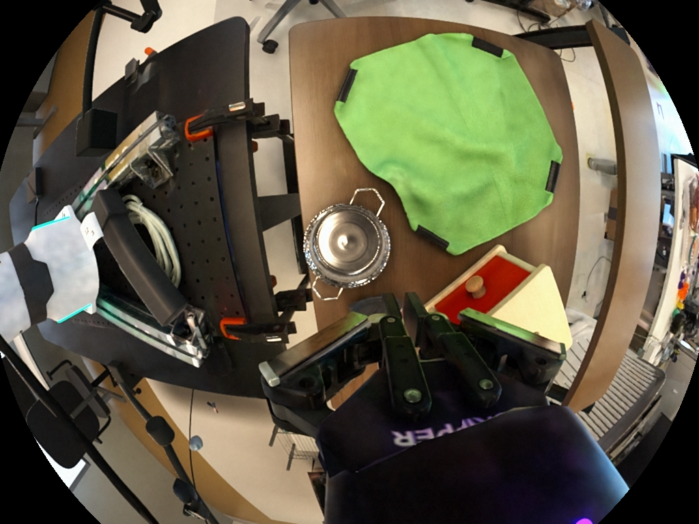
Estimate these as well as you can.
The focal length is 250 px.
depth from camera for the dark grey block at (162, 303)
A rough figure will do.

Its depth is about 24 centimeters.

Is the separation between the silver pot at (329, 243) and the camera under 63 centimeters? (yes/no)

Yes

What's the camera depth reading for the green cloth at (399, 115)? A rough figure will do.

26 centimeters or so.

Estimate the real-world distance between pixel (471, 286) and the silver pot at (329, 243). A rough figure will do.

Estimated: 18 centimeters.

How far is pixel (572, 200) from where the picture was taken? A rough figure will do.

It's about 28 centimeters away.

Need depth of pixel (144, 238) from the camera. A rough figure will do.

Approximately 28 centimeters.

